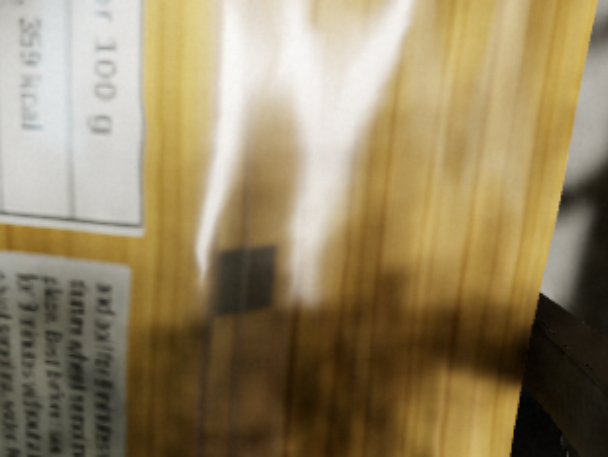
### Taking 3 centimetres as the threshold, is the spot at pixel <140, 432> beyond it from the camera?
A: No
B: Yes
B

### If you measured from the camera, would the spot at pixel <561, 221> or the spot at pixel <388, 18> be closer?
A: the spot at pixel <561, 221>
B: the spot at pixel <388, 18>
B

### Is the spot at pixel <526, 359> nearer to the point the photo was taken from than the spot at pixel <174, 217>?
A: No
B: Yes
A

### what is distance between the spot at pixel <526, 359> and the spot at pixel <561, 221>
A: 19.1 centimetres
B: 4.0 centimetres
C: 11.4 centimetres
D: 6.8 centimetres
D

